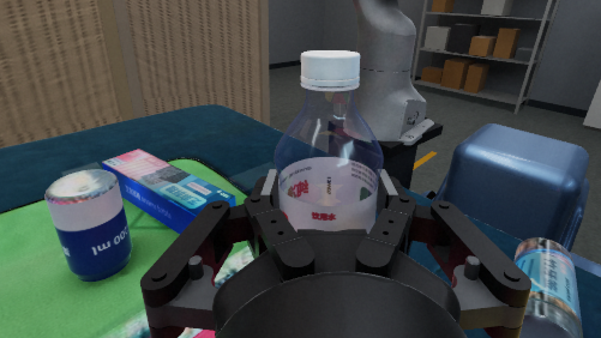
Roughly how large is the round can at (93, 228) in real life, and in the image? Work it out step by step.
Physical size ≈ 11.0 cm
Edges: (75, 172), (110, 276)
Size in the image = sqrt((110 - 75)^2 + (276 - 172)^2) = 110 px
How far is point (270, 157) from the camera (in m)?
0.577
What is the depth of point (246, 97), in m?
1.293
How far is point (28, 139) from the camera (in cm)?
89.3
